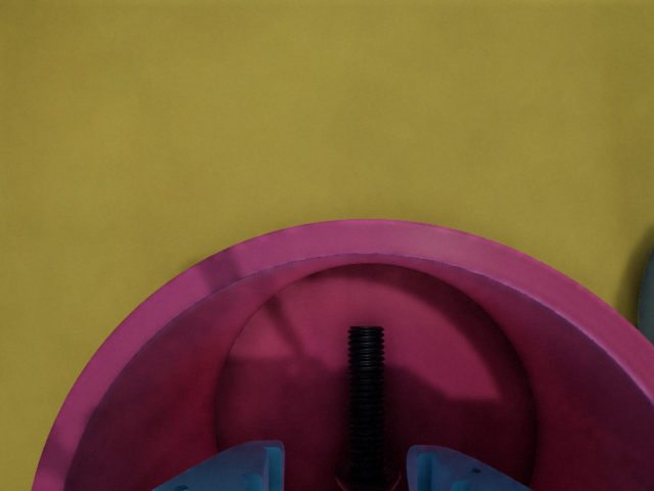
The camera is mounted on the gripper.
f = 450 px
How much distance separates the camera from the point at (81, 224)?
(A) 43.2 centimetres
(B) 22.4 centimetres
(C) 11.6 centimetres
(C)
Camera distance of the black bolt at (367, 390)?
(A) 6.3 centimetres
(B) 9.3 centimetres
(B)
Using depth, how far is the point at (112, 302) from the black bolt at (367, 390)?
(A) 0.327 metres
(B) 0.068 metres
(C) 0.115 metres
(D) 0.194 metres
(B)
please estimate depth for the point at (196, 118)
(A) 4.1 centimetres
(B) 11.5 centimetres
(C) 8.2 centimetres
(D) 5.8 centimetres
(B)
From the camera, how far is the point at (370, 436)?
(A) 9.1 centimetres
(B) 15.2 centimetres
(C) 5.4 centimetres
(A)
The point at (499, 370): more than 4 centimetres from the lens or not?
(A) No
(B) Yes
(B)
